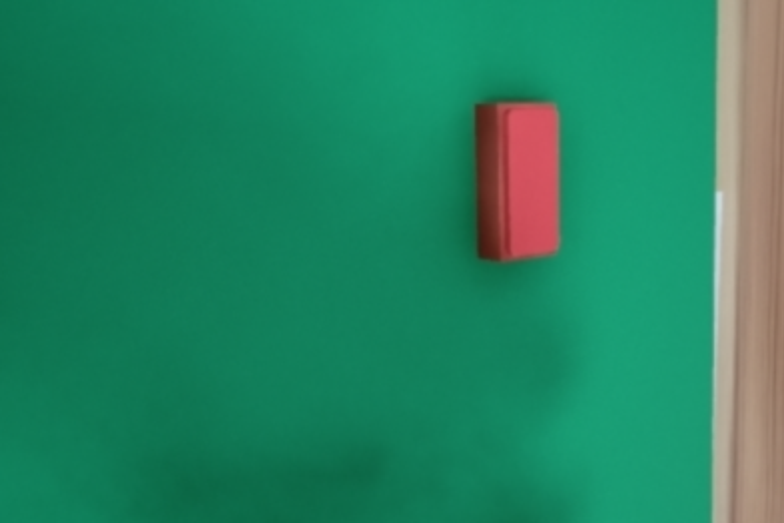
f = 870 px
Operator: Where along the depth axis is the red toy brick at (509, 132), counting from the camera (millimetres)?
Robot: Depth: 172 millimetres.
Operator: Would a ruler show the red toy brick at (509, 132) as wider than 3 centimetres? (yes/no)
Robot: No.
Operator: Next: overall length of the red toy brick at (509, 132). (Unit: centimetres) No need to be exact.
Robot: It's about 3 centimetres long.
